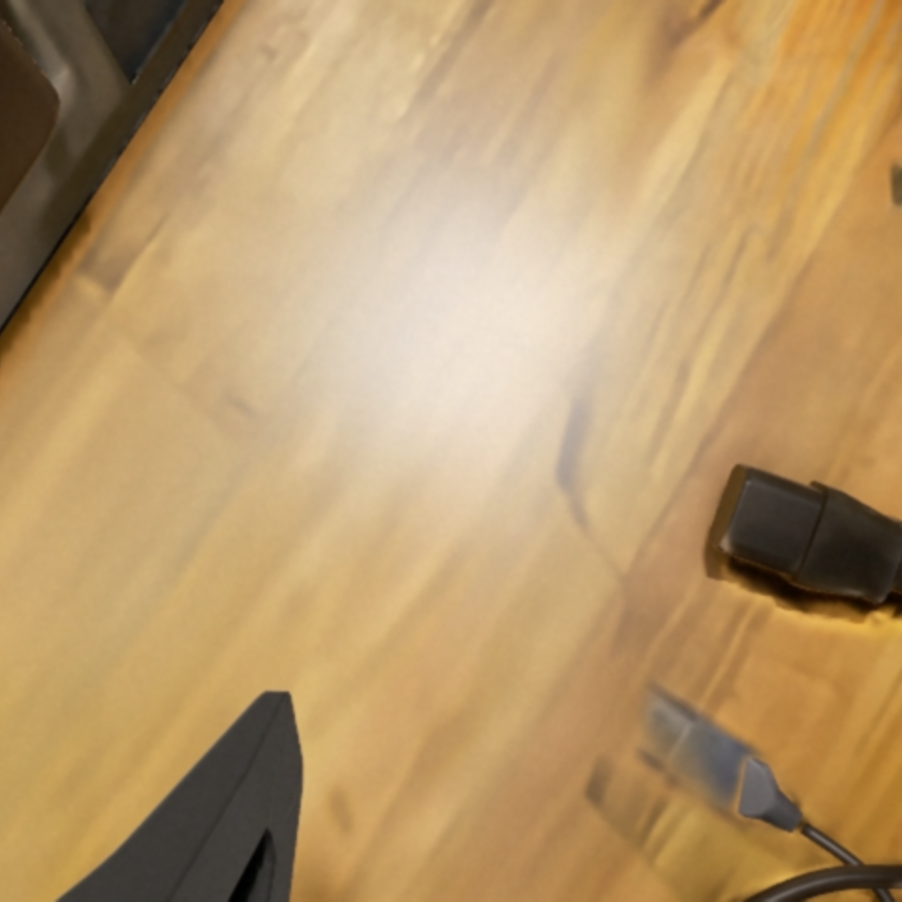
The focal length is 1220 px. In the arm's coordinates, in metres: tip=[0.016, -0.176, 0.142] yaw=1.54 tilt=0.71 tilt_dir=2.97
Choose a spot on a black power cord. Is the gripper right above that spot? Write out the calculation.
Black power cord: pixel (829, 559)
Where the gripper would land: (505, 630)
Gap right in the image ~ 0.073 m
Gap up in the image ~ 0.018 m
Image right, in the arm's axes = (cos(yaw), sin(yaw)) = (cos(1.54), sin(1.54)) = (0.031, 1.000)
Image up, in the arm's axes = (-sin(yaw), cos(yaw)) = (-1.000, 0.031)
Move = gap right * image right + gap up * image up = 0.073 * (0.031, 1.000) + 0.018 * (-1.000, 0.031) = (-0.016, 0.074) m
Goal = tip + move = (0.016, -0.176) + (-0.016, 0.074) = (0.000, -0.102) m
Distance to move = sqrt((-0.016)**2 + 0.074**2) = 0.076 m
Lined up (within 0.02 m)? 0.076 >= 0.02, so no
